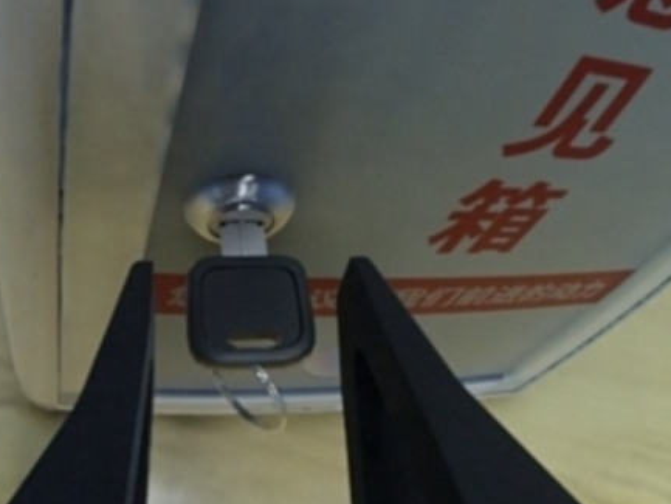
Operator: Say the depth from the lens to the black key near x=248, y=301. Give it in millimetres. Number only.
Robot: 110
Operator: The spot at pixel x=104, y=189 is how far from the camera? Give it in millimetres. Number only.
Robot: 105
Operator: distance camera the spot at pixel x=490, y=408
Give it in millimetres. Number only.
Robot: 289
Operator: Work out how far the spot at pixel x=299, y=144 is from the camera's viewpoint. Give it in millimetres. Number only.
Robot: 109
